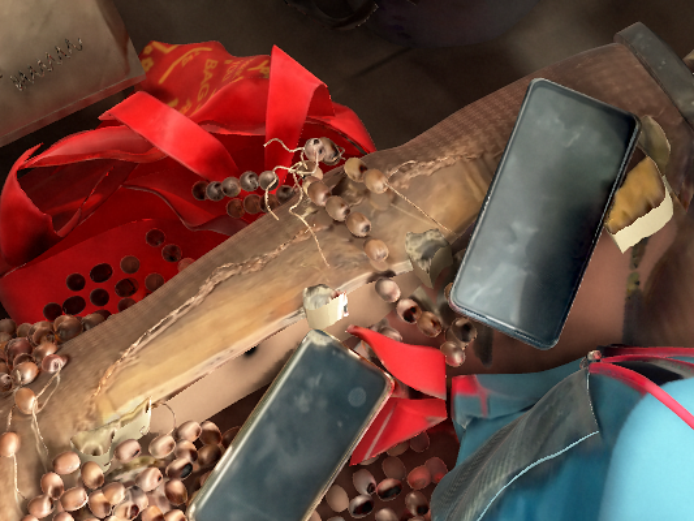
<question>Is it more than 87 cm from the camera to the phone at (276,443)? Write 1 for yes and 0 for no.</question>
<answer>1</answer>
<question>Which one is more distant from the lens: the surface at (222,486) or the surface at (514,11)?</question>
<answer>The surface at (514,11)</answer>
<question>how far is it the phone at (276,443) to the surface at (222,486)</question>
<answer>4 cm</answer>
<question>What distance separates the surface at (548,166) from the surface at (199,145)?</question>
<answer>25 cm</answer>
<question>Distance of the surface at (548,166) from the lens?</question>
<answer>187 cm</answer>
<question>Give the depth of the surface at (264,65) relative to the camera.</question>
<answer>213 cm</answer>
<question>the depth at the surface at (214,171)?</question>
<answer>201 cm</answer>
